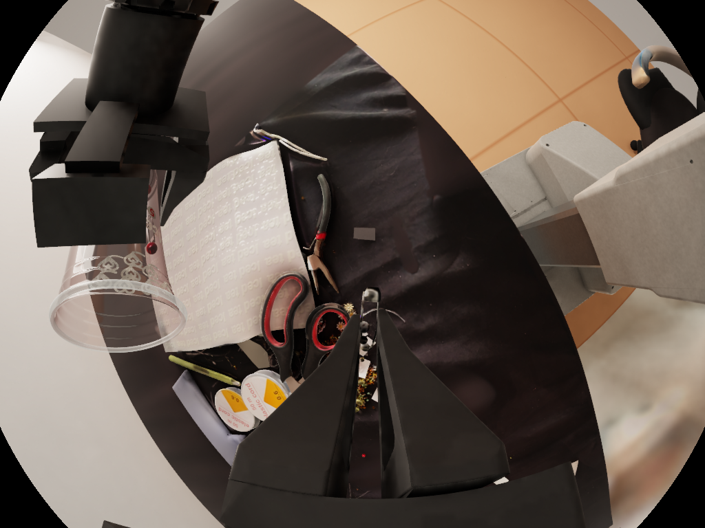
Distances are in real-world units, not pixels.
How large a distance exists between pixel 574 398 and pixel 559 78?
4.590ft

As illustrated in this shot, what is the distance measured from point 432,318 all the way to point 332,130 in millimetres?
214

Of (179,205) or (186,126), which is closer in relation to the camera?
(186,126)

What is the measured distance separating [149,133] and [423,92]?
114.1cm

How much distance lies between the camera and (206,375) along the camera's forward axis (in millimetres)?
288

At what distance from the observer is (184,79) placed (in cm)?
31.7

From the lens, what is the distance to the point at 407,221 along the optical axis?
241 mm

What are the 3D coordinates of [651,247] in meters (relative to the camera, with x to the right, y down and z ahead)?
(0.370, -0.020, 0.180)

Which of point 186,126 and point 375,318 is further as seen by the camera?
point 375,318

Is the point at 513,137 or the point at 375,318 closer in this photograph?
the point at 375,318

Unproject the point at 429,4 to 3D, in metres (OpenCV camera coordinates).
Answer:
(0.415, -1.394, 0.907)

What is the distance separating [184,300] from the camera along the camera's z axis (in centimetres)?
26.3

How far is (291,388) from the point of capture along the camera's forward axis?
25.5 cm

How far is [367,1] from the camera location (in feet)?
3.228

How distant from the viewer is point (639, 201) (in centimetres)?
17.9

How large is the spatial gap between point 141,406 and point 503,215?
0.645 metres

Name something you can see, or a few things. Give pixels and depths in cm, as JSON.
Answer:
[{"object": "safety pin", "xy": [373, 293], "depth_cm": 10.2}, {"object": "elastic cord spool", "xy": [233, 417], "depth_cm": 27.7}, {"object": "black handled scissors", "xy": [313, 343], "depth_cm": 24.7}, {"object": "grey handled pliers", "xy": [316, 258], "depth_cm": 25.4}]

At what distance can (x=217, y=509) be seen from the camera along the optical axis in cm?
31.7
